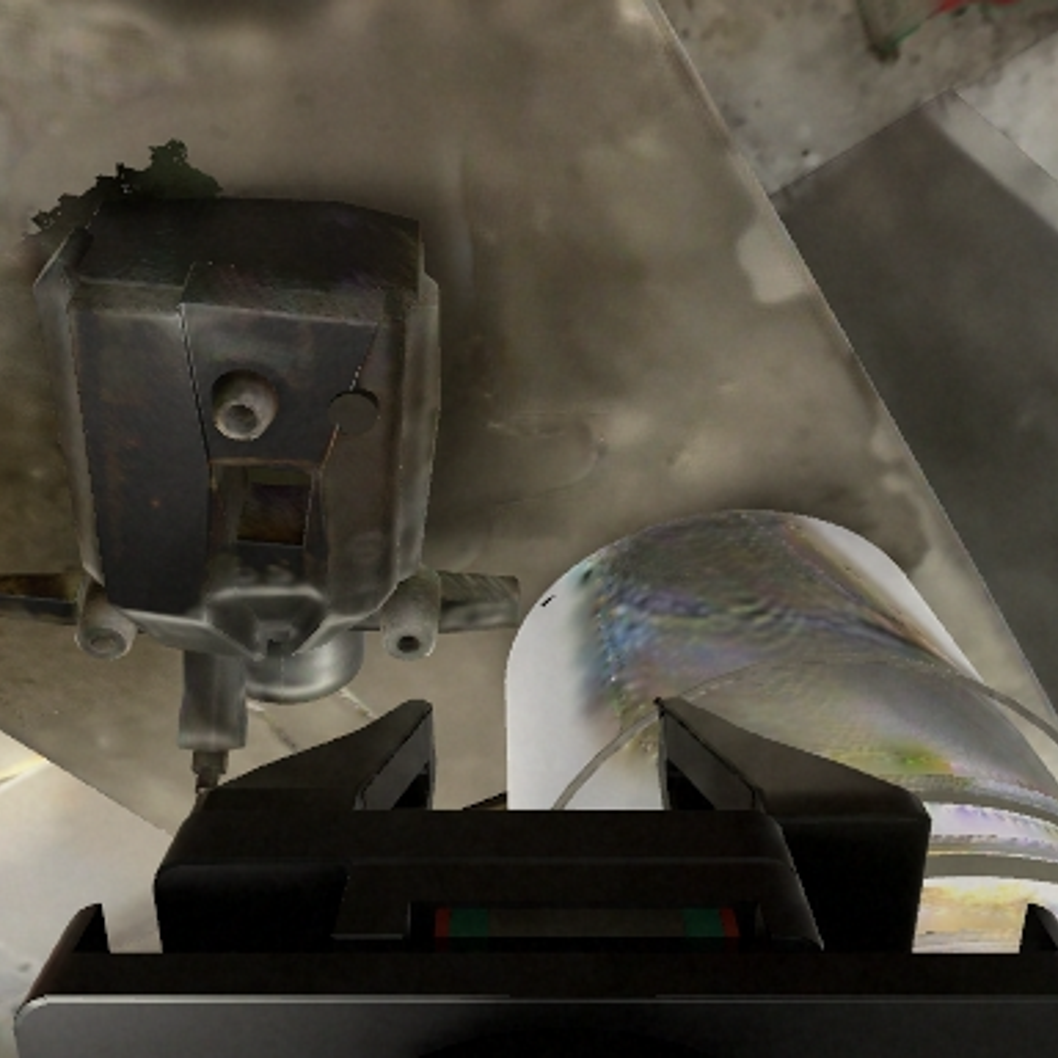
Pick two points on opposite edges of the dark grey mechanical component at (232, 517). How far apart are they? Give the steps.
Physical span ≈ 15.3 cm
Edge pixels: (146, 201), (284, 705)
Span in pixels = √((284 − 146)² + (705 − 201)²) = 523 px
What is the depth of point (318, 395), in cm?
25.2
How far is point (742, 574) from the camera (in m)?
0.34
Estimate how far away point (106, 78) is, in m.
0.27
